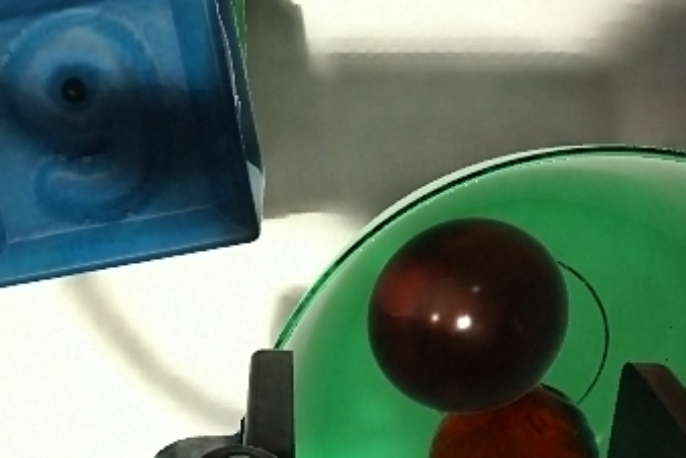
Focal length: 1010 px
I need to move sideways to line up with pixel (5, 390), and the move is 11.4 cm to the left.
In the photo, the blue block at (37, 90) is found to the left of the gripper.
Horizontally, the small red toy at (490, 456) is offset from the gripper to the right.
